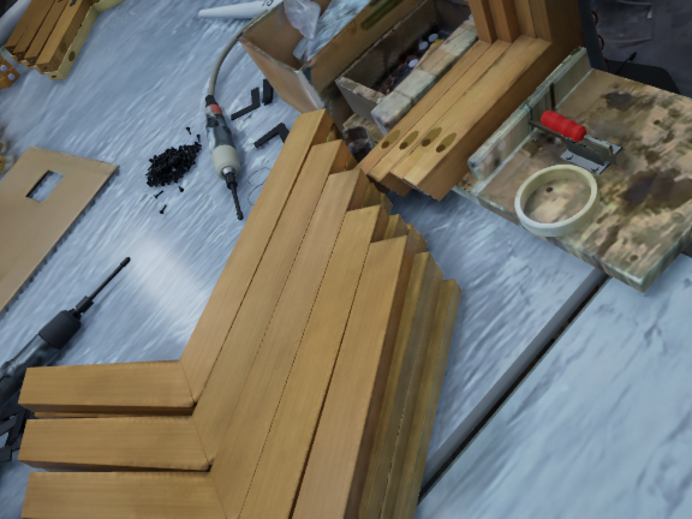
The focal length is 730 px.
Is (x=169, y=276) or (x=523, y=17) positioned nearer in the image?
(x=523, y=17)

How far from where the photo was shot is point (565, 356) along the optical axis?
760 millimetres

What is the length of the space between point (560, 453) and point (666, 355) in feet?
0.47

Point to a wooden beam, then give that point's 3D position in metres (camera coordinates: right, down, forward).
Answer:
[69,17], at (-0.680, -0.596, 1.832)

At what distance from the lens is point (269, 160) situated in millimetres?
1195

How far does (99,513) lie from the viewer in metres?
0.78

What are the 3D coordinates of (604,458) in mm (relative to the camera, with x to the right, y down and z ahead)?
(245, 188, 680)

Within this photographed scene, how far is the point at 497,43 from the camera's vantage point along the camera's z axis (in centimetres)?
96.8

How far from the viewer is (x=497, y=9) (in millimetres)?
928

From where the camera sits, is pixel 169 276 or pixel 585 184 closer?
pixel 585 184

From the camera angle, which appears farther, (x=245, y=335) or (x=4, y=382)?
(x=4, y=382)

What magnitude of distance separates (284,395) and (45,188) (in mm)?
950

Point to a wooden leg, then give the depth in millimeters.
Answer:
[508, 11], 926 millimeters

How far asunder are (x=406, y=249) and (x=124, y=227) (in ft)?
2.13

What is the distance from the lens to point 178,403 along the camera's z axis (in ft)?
2.68

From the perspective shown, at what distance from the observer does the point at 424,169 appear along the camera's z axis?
90.0cm

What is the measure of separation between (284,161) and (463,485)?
487 mm

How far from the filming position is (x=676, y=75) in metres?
1.92

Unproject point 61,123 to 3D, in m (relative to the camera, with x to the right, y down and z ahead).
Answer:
(-0.619, -0.298, 1.626)
